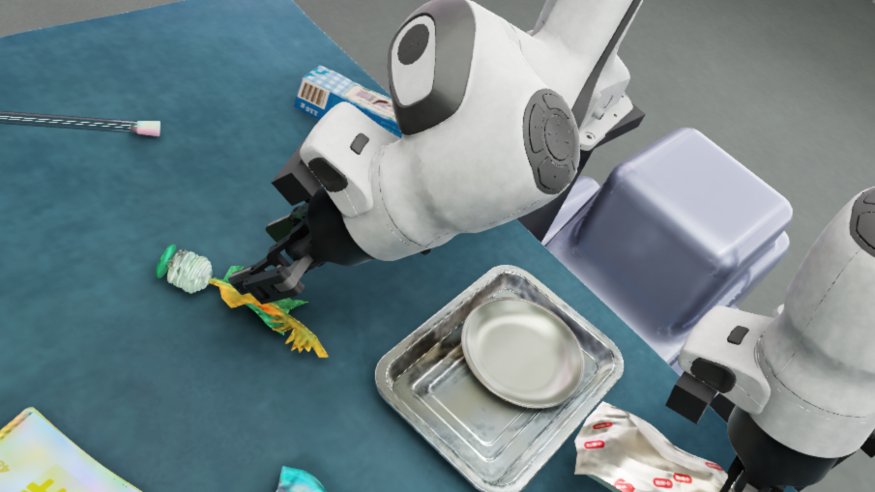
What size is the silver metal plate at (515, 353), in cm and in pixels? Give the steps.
True size: about 13.6 cm
Edges: (476, 306), (569, 399)
Size in the image = sqrt((569 - 476)^2 + (399 - 306)^2) = 132 px
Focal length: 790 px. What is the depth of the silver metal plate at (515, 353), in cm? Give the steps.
Distance = focal length * true size / size in the image = 790 * 13.6 / 132 = 81.4 cm
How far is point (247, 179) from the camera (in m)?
0.927
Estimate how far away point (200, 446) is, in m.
0.700
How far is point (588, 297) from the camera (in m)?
0.933
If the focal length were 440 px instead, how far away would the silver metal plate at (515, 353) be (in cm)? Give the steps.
Distance = focal length * true size / size in the image = 440 * 13.6 / 132 = 45.3 cm
